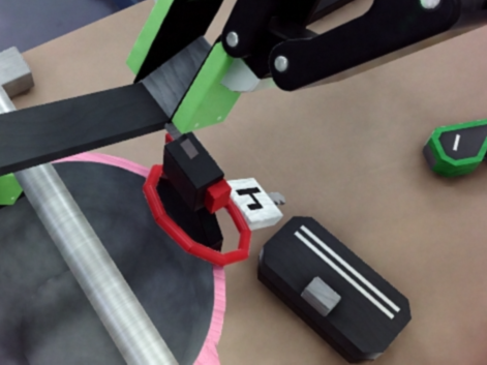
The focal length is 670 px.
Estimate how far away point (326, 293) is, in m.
0.46
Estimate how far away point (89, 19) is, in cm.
176.9
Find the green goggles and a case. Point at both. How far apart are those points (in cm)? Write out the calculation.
Green goggles: at (459, 152), depth ≈ 54.8 cm
Case: at (337, 292), depth ≈ 47.3 cm
Offset in the image plane ≈ 15.6 cm
Depth offset = 54.8 - 47.3 = 7.5 cm
Distance = √(offset in the image plane² + depth offset²) = √(15.6² + 7.5²) = 17.3 cm
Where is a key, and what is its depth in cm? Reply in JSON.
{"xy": [256, 204], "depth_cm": 40.1}
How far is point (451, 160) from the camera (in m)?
0.54
